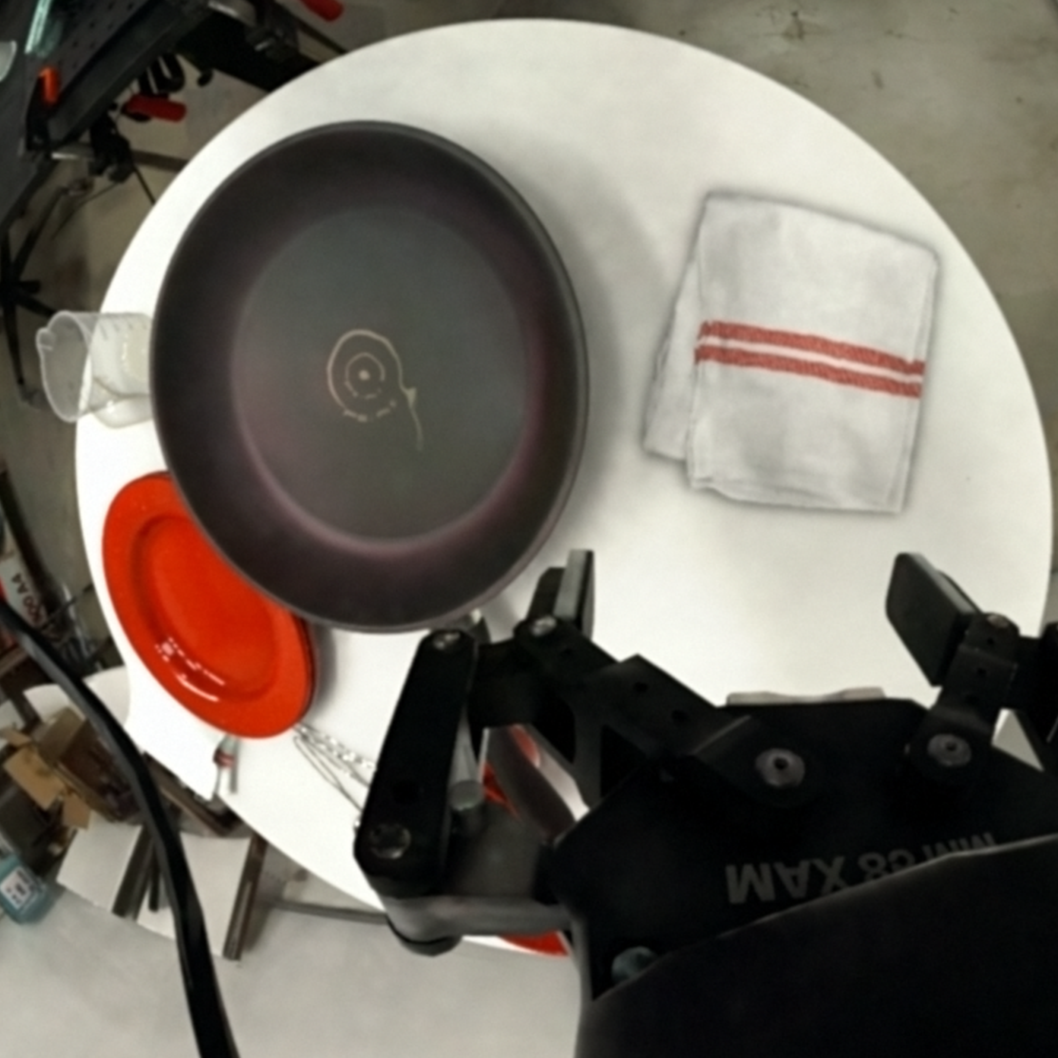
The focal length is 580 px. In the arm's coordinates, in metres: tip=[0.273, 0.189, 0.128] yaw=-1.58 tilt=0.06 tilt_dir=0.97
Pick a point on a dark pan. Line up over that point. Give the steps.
Dark pan: at (329, 288)
Where the gripper would land: (706, 438)
Offset right in the picture: about -0.243 m
Offset up in the picture: about 0.095 m
Picture right, in the arm's axes = (cos(yaw), sin(yaw)) = (cos(-1.58), sin(-1.58)) = (-0.009, -1.000)
Picture up, in the arm's axes = (-sin(yaw), cos(yaw)) = (1.000, -0.009)
Move = offset right * picture right + offset up * picture up = -0.243 * (-0.009, -1.000) + 0.095 * (1.000, -0.009) = (0.097, 0.242) m
Goal = tip + move = (0.273, 0.189) + (0.097, 0.242) = (0.370, 0.431) m
Distance to move = sqrt(0.097^2 + 0.242^2) = 0.261 m
Lined up already (within 0.02 m)? 0.261 >= 0.02, so no
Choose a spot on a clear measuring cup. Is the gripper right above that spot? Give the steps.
Clear measuring cup: at (113, 383)
Where the gripper would land: (706, 438)
Offset right in the picture: about -0.416 m
Offset up in the picture: about 0.049 m
Picture right, in the arm's axes = (cos(yaw), sin(yaw)) = (cos(-1.58), sin(-1.58)) = (-0.009, -1.000)
Picture up, in the arm's axes = (-sin(yaw), cos(yaw)) = (1.000, -0.009)
Move = offset right * picture right + offset up * picture up = -0.416 * (-0.009, -1.000) + 0.049 * (1.000, -0.009) = (0.053, 0.416) m
Goal = tip + move = (0.273, 0.189) + (0.053, 0.416) = (0.326, 0.605) m
Distance to move = sqrt(0.053^2 + 0.416^2) = 0.419 m
Lined up (within 0.02 m)? 0.419 >= 0.02, so no
